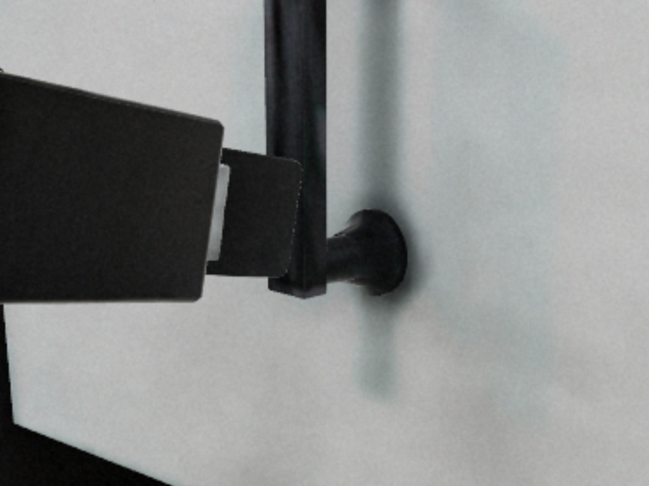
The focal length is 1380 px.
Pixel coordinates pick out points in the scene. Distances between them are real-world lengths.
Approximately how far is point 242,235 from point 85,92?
7.5 cm

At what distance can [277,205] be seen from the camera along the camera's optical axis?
0.250m

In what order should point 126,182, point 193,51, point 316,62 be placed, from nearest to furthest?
point 126,182 → point 316,62 → point 193,51

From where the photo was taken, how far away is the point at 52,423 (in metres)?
0.433

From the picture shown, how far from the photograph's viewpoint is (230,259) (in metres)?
0.242

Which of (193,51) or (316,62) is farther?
(193,51)

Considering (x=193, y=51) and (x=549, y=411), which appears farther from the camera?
(x=193, y=51)

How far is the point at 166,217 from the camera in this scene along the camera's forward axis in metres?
0.191

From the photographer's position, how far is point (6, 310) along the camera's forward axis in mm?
440

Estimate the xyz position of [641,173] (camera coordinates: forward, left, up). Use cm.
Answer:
(26.4, -6.1, 1.3)

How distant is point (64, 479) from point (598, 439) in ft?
0.790

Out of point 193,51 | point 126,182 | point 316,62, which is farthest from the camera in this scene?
point 193,51

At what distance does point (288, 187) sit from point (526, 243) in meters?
0.061

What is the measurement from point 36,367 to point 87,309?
38 mm

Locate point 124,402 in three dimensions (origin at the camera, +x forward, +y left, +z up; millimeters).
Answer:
(403, 58, -46)

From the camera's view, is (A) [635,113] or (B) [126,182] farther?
(A) [635,113]

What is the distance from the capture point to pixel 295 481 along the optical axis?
35.4cm

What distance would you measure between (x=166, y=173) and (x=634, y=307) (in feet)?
0.387

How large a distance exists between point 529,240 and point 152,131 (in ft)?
0.398

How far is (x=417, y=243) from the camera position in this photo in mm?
309

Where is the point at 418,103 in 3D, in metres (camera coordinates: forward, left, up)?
(0.301, -0.021, 0.031)

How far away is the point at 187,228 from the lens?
0.196m

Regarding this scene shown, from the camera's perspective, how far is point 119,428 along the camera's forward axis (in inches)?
16.02
